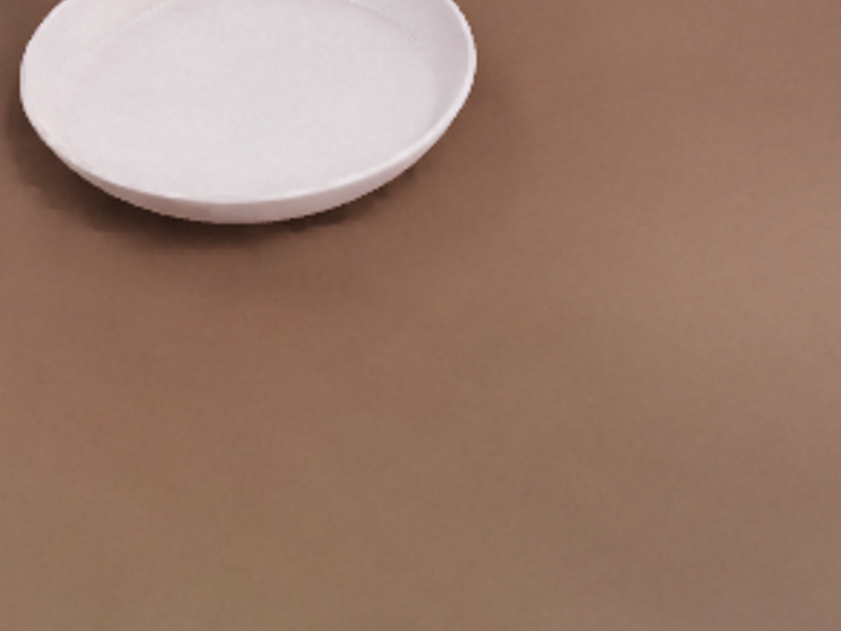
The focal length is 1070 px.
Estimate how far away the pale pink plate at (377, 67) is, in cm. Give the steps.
Physical span: about 18.1 cm
Edges: (20, 80), (472, 80)
Span in the image = 472 - 20 = 452 px
Distance from the camera = focal length * physical span / span in the image = 1070 * 18.1 / 452 = 42.8 cm
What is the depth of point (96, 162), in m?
0.421
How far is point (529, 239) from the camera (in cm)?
39.1
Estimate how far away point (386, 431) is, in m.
0.336
